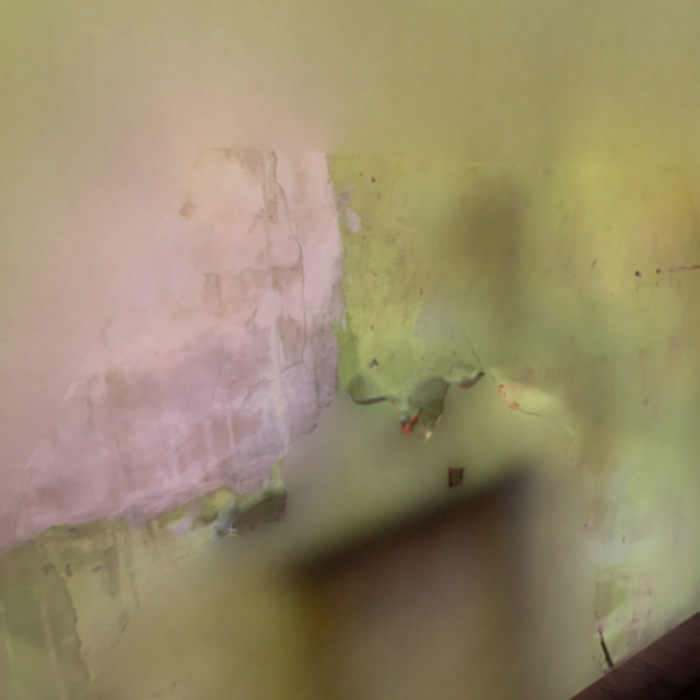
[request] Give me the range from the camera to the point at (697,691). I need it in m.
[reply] 1.49 metres
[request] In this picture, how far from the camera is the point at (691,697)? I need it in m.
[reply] 1.48 metres
